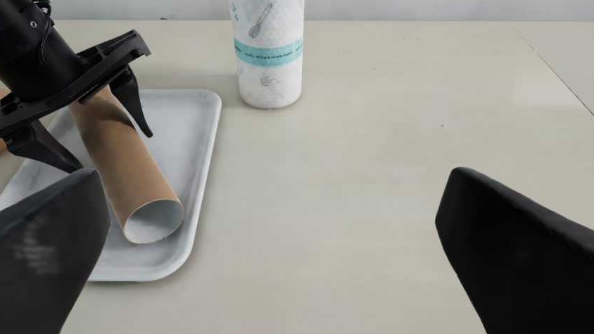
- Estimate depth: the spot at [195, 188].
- 33.6 cm
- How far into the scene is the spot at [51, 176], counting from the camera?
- 35.1 cm
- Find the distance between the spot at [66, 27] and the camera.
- 59.9 cm
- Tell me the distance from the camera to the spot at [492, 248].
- 8.7 cm
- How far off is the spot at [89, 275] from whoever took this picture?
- 9.6 cm
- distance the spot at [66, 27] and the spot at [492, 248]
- 73.0 cm
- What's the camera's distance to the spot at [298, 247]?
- 30.7 cm
